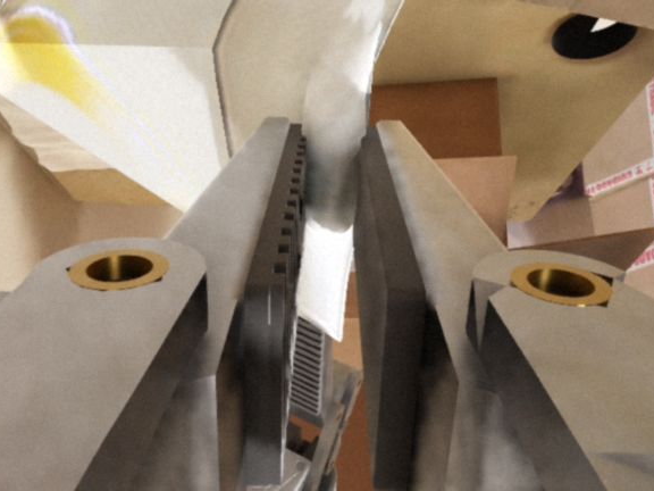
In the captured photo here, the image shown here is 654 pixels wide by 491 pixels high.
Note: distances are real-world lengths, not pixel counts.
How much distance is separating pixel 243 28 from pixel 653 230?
0.440m

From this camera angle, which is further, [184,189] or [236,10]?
[184,189]

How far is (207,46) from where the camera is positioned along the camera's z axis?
0.138m

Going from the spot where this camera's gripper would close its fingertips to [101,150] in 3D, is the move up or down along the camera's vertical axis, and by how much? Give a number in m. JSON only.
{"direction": "up", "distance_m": 0.020}

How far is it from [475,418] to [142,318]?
0.065 ft

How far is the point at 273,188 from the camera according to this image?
74mm

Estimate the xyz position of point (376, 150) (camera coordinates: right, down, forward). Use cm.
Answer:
(0.7, -1.3, 9.2)

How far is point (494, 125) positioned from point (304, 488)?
351mm

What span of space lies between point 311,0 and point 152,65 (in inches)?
2.38

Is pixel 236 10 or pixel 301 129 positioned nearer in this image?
pixel 301 129

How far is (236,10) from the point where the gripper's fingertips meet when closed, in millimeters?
46

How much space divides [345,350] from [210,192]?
2.401ft

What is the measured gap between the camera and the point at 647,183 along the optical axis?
166.3 cm

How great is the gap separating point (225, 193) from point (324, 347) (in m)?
0.170

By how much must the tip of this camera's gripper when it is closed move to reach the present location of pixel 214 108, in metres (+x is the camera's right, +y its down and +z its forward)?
(-0.027, -0.021, 0.038)

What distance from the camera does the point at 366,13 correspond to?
0.102m

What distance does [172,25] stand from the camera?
0.487 feet

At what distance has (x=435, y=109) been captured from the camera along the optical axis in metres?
0.539

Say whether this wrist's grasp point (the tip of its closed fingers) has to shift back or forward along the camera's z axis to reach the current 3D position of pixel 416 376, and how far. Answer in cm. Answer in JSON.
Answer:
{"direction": "back", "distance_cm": 5.7}

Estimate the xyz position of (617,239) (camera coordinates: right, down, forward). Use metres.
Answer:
(0.219, -0.005, 0.490)

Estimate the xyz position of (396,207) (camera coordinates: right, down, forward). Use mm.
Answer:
(7, -4, 69)

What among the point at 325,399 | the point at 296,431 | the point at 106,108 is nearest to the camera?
the point at 106,108

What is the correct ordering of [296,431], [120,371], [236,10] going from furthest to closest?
[296,431]
[236,10]
[120,371]

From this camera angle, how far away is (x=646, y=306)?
0.123 ft

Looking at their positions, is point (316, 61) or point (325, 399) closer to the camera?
point (316, 61)

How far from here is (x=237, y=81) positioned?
0.130m

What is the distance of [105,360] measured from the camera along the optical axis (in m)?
0.030
